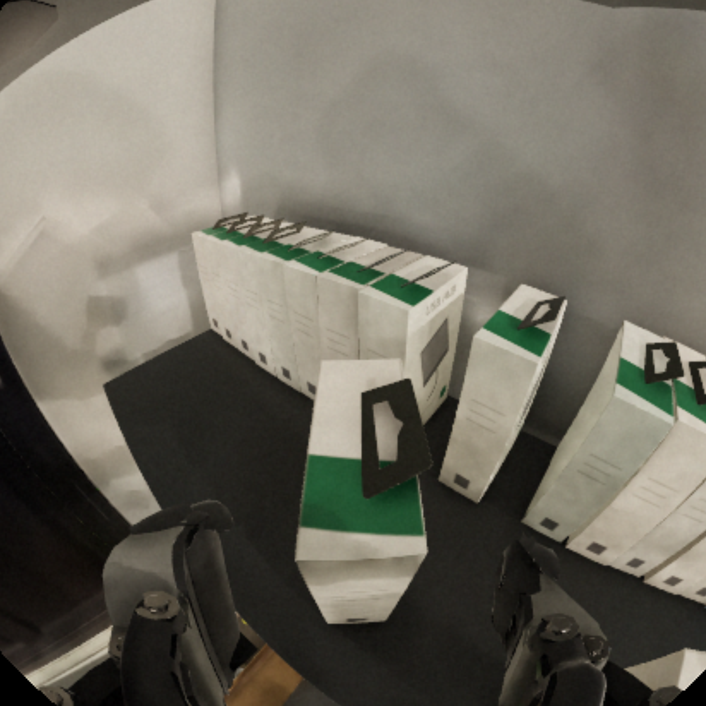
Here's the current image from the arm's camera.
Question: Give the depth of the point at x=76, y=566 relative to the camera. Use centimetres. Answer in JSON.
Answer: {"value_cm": 53.6}

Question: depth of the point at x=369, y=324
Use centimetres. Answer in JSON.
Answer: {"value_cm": 24.4}

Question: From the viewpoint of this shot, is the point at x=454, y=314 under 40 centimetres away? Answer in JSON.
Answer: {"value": true}

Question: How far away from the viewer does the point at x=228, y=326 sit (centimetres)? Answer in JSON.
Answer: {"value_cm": 43.8}

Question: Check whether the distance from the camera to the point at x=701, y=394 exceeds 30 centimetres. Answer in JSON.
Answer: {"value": false}

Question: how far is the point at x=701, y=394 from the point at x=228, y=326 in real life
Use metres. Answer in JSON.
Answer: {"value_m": 0.501}

